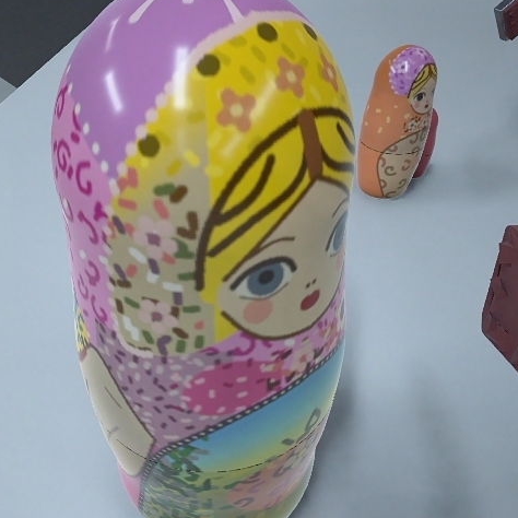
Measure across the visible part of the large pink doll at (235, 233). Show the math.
Actual span ~ 5.9 cm
Endpoints: (65, 233), (346, 233)
Apparent span = 346 - 65 = 281 px
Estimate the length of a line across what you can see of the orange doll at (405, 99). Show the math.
Actual span ~ 3.7 cm
Endpoints: (369, 92), (432, 105)
Apparent span = sqrt((432 - 369)**2 + (105 - 92)**2) = 64 px
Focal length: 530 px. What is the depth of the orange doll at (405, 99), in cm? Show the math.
Depth = focal length * actual span / apparent span = 530 * 3.7 / 64 = 30.6 cm
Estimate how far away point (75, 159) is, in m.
0.095
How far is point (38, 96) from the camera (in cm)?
48.6
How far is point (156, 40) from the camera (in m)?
0.086
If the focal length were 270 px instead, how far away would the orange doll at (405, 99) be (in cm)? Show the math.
Depth = focal length * actual span / apparent span = 270 * 3.7 / 64 = 15.6 cm
